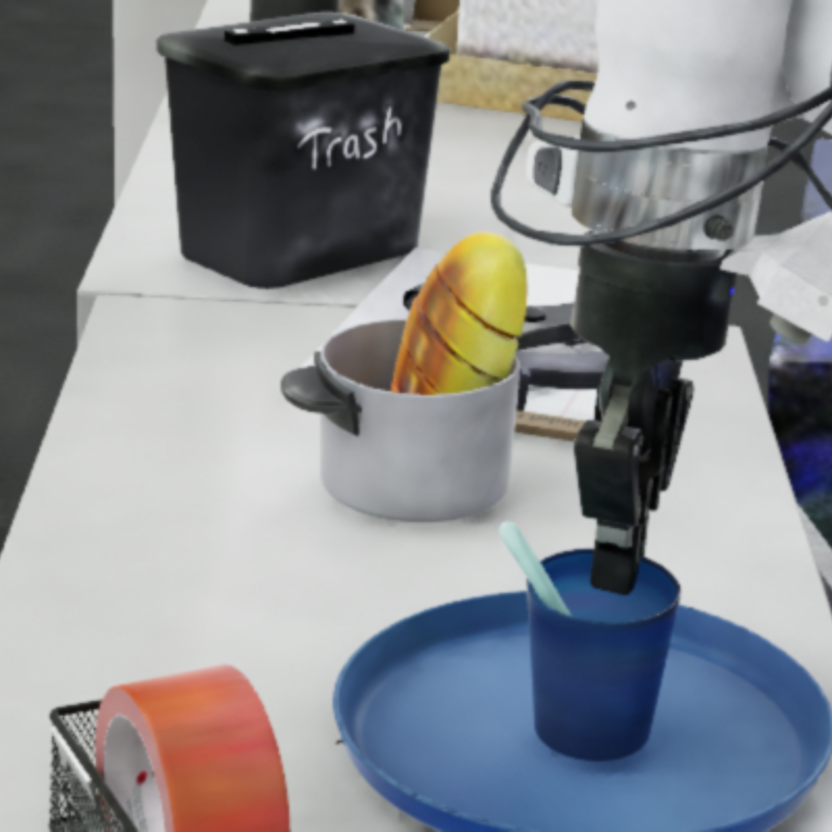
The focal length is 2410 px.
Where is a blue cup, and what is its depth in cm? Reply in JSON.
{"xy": [610, 662], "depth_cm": 114.5}
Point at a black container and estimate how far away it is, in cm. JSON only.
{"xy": [310, 182], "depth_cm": 174.2}
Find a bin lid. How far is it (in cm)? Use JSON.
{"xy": [346, 50], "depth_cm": 175.6}
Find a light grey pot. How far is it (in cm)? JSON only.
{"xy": [367, 473], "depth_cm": 140.6}
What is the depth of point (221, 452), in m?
1.49
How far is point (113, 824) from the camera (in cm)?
101.7
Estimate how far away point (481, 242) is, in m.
1.44
